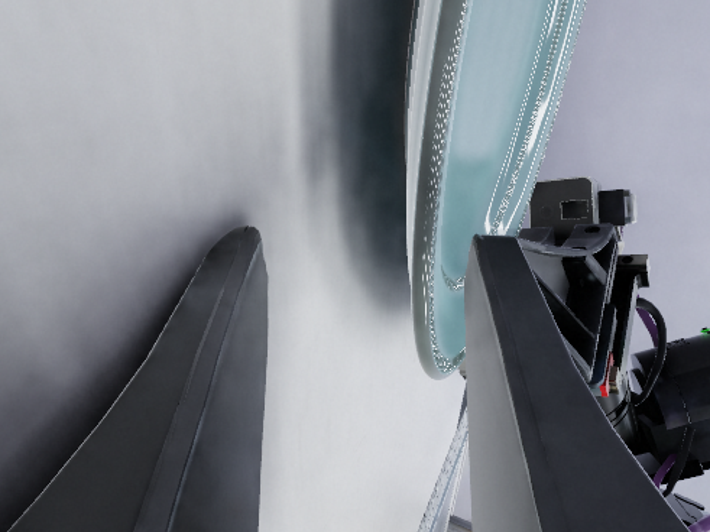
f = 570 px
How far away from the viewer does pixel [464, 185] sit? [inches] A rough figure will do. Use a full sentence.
The distance from the camera to pixel [464, 185] comes out to 7 in.

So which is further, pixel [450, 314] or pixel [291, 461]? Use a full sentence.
Looking at pixel [450, 314] and pixel [291, 461], the one further back is pixel [450, 314].

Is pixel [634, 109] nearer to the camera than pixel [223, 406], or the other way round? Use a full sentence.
Between pixel [223, 406] and pixel [634, 109], the one that comes first in depth is pixel [223, 406].

